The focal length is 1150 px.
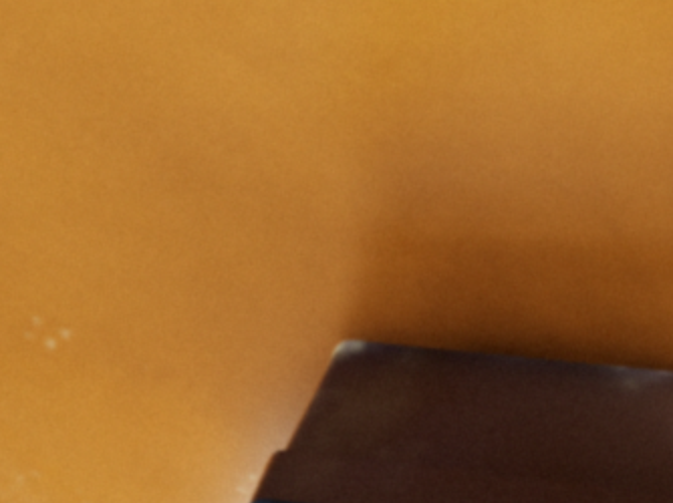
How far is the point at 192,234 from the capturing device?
0.497 ft

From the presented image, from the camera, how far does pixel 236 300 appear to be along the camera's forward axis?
156mm

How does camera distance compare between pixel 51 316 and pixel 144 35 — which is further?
pixel 51 316

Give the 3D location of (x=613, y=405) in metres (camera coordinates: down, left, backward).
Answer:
(0.019, -0.034, -0.140)

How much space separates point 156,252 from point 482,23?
0.06 meters

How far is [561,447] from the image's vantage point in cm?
13.5

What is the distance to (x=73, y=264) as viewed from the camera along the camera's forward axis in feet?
0.53

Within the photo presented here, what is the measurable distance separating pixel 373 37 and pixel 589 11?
24 millimetres

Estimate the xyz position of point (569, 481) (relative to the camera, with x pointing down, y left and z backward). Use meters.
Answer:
(0.026, -0.027, -0.131)

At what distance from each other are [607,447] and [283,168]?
51 mm

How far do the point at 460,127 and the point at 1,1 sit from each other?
56 mm

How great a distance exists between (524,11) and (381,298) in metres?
0.04

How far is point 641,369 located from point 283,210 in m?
0.05

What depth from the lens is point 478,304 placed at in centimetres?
14.6

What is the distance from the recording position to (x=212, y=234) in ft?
0.49

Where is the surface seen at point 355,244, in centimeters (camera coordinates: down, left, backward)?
(-0.1, -0.2, -14.6)

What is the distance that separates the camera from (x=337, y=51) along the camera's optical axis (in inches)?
5.12

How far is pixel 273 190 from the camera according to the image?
144mm

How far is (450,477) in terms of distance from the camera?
0.13 m
